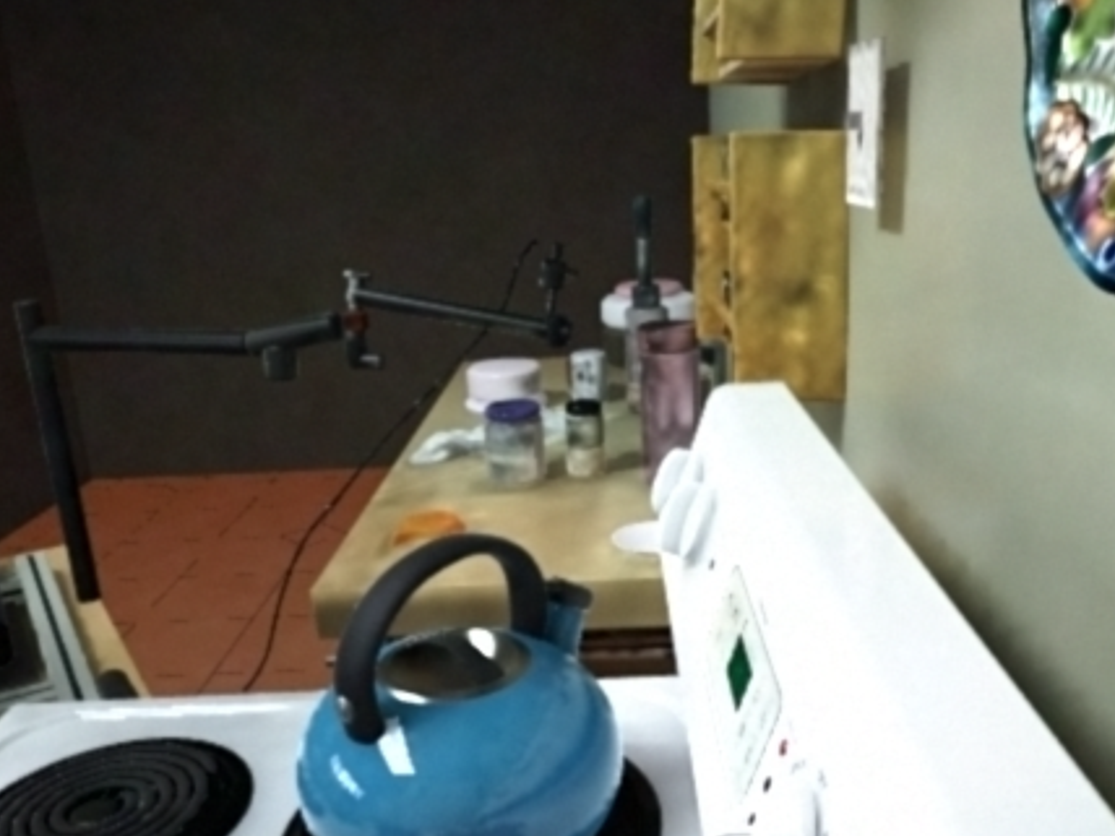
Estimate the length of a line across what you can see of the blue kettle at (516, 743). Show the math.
True size ≈ 18.4 cm
Edge pixels: (333, 672), (619, 783)
Apparent size = √((619 - 333)² + (783 - 672)²) = 307 px
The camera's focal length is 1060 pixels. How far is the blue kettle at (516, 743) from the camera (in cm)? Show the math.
Distance = focal length × true size / apparent size = 1060 × 18.4 / 307 = 63.5 cm
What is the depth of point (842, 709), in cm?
36.2
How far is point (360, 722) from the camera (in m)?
0.591
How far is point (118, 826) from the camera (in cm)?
69.4
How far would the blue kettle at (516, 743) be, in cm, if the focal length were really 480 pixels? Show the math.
Distance = focal length × true size / apparent size = 480 × 18.4 / 307 = 28.8 cm
